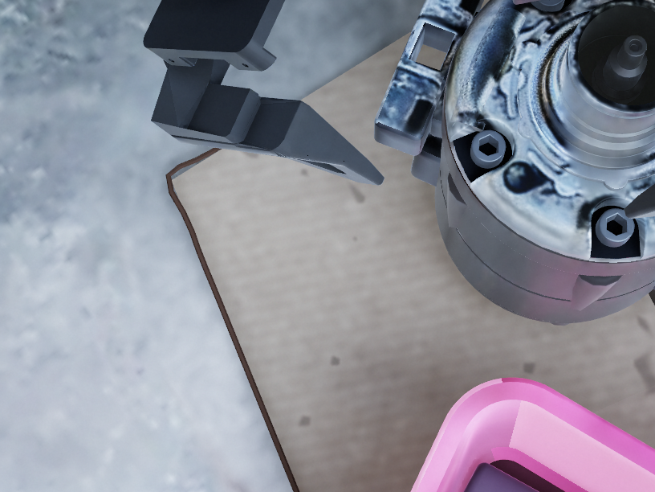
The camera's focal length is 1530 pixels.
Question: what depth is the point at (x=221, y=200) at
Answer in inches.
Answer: 29.2 inches

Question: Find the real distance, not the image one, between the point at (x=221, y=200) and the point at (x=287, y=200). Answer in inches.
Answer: 1.3 inches

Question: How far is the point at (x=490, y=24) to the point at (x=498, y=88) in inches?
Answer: 1.0 inches

